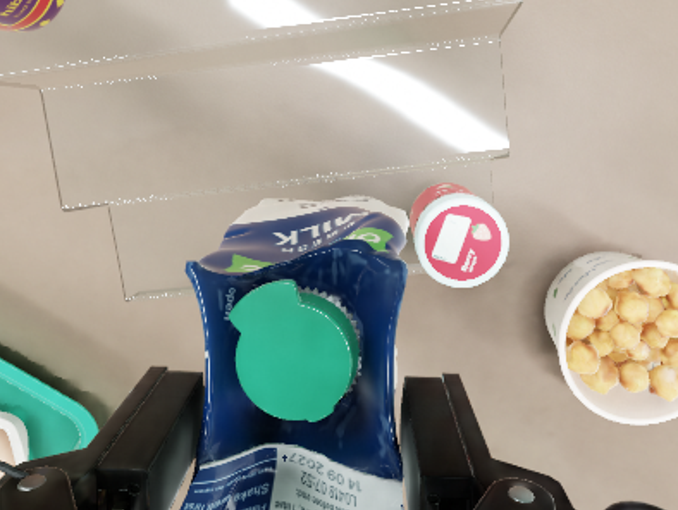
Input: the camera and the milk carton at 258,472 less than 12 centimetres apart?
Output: No
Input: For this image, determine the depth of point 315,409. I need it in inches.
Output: About 6.0 inches
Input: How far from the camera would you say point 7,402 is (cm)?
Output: About 51.6 centimetres
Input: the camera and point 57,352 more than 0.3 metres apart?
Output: Yes
